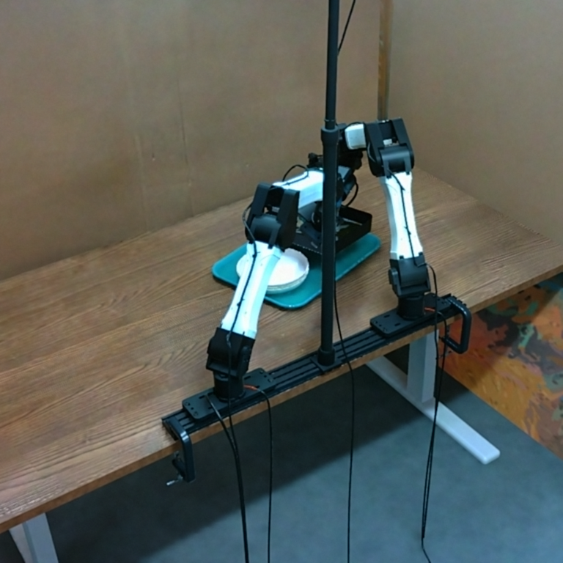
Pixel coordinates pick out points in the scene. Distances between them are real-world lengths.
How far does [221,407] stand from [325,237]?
417 millimetres

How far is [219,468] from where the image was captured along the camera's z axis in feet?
8.989

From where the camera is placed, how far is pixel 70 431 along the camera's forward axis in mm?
1846

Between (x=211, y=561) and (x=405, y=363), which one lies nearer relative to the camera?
(x=211, y=561)

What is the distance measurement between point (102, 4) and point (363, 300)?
0.967 meters

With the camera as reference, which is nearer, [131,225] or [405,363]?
[131,225]

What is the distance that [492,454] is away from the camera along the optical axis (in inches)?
106.72

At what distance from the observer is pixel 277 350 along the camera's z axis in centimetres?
204.9

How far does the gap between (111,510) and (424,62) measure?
161.8cm

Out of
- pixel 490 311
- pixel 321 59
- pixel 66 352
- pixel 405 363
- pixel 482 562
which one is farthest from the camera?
pixel 405 363

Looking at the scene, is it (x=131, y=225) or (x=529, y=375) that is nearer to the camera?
(x=131, y=225)

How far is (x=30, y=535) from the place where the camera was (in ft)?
7.251

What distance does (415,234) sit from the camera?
79.69 inches

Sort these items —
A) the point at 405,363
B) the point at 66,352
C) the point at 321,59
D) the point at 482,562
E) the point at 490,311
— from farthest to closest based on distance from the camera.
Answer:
the point at 405,363
the point at 490,311
the point at 321,59
the point at 482,562
the point at 66,352

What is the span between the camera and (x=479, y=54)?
240.5cm

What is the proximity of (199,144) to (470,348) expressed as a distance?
1140 mm

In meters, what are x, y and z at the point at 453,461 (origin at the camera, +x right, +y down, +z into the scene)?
(0.533, 0.558, 2.731)

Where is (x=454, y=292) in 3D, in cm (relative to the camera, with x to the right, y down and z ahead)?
(43.7, 2.7, 221.9)

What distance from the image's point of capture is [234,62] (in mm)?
2417

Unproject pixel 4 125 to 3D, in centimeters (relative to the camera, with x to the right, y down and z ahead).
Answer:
(-68.0, -38.3, 216.4)

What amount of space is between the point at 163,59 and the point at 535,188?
1054 mm

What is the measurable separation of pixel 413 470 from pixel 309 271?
31.35 inches

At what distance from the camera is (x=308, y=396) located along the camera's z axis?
9.840 feet
